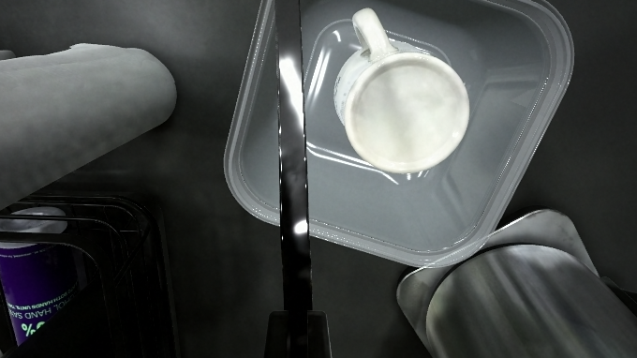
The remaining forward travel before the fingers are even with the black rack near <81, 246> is nine centimetres.
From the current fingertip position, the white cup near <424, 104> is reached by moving seven centimetres to the right, six centimetres up and eleven centimetres forward.
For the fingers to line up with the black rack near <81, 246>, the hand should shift thirteen centimetres to the left.
